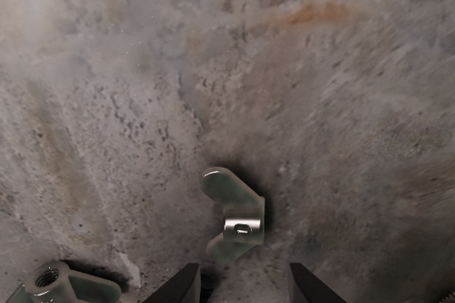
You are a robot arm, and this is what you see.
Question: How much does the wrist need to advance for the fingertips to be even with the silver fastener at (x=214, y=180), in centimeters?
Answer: Estimated 2.2 centimeters.

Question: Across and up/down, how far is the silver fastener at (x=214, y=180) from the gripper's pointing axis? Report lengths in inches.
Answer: It's 0.4 inches left and 0.9 inches up.

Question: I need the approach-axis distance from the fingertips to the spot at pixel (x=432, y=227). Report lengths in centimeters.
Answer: Close to 3.9 centimeters.

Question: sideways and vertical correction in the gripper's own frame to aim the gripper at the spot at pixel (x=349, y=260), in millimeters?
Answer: The gripper should go 49 millimeters right and 29 millimeters down.

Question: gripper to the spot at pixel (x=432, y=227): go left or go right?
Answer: Going by the photo, right.

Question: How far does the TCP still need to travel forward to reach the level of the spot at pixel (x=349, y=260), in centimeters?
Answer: About 4.0 centimeters, forward only.

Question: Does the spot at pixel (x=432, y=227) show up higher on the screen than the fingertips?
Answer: Yes.

